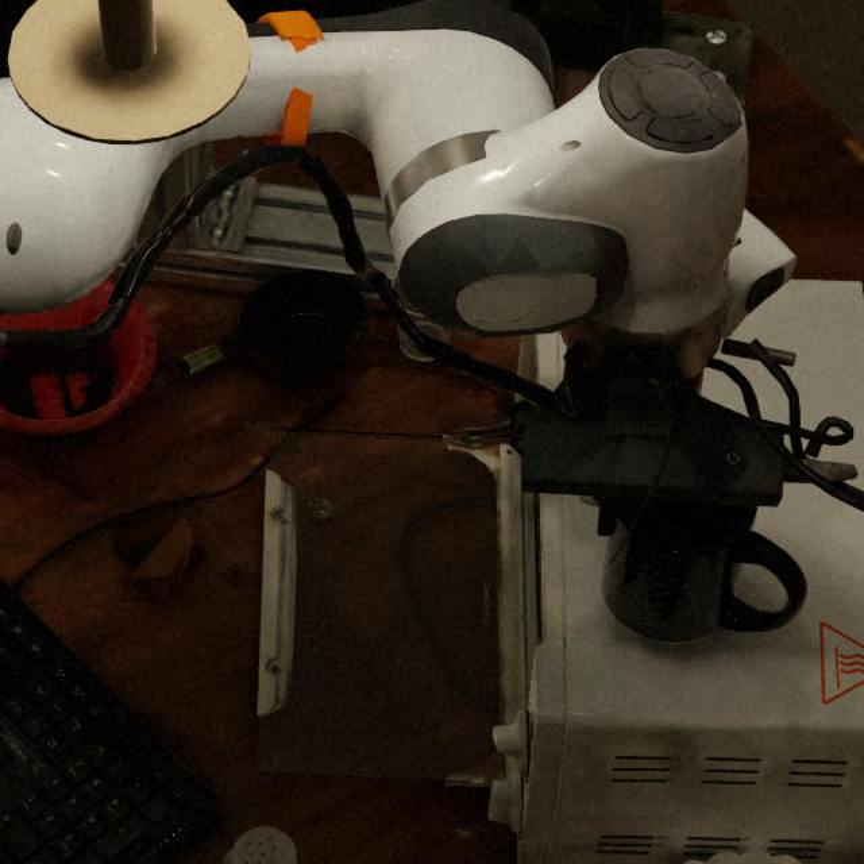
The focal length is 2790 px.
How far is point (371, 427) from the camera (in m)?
2.028
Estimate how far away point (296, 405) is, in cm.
203.8
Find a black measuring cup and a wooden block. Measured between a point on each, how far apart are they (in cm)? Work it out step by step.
Black measuring cup: pixel (297, 315), depth ≈ 208.6 cm
Wooden block: pixel (159, 571), depth ≈ 192.1 cm
Offset across the image ≈ 20.3 cm
Depth offset = 208.6 - 192.1 = 16.5 cm
Straight-line distance = √(offset across the image² + depth offset²) = √(20.3² + 16.5²) = 26.2 cm
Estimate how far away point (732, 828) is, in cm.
172.6
